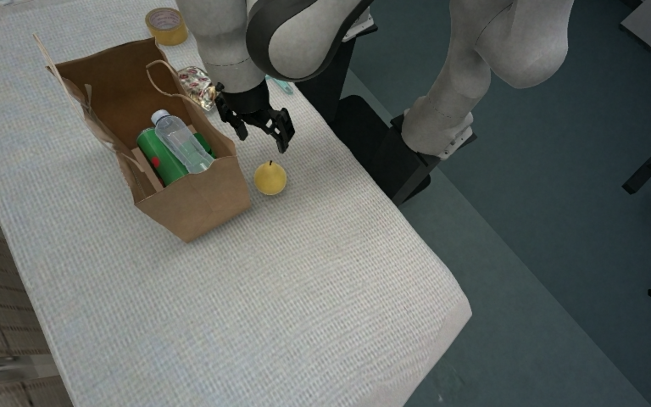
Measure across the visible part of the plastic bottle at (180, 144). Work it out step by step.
Physical span ≈ 5.6 cm
Opposite edges: (172, 152), (193, 134)
Apparent span = √((193 − 172)² + (152 − 134)²) = 28 px
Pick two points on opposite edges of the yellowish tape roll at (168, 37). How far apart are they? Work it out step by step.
Physical span ≈ 11.1 cm
Opposite edges: (158, 7), (175, 45)
Apparent span = √((175 − 158)² + (45 − 7)²) = 42 px
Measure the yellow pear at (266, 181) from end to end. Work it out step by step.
Physical span ≈ 7.3 cm
Opposite edges: (259, 189), (281, 167)
Apparent span = √((281 − 259)² + (189 − 167)²) = 31 px
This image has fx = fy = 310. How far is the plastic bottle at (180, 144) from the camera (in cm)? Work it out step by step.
Depth = focal length × physical span / apparent span = 310 × 5.6 / 28 = 62.0 cm
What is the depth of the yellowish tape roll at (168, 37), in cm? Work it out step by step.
Depth = focal length × physical span / apparent span = 310 × 11.1 / 42 = 81.9 cm
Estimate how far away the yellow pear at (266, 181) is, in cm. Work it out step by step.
Depth = focal length × physical span / apparent span = 310 × 7.3 / 31 = 73.0 cm
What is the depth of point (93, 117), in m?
0.506
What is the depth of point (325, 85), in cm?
116.1
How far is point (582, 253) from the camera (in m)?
1.675
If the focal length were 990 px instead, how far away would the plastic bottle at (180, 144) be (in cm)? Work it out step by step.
Depth = focal length × physical span / apparent span = 990 × 5.6 / 28 = 198.0 cm
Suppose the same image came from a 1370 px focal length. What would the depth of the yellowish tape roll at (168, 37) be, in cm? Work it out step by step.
Depth = focal length × physical span / apparent span = 1370 × 11.1 / 42 = 362.1 cm
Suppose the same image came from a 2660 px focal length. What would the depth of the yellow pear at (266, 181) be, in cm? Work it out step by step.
Depth = focal length × physical span / apparent span = 2660 × 7.3 / 31 = 626.4 cm
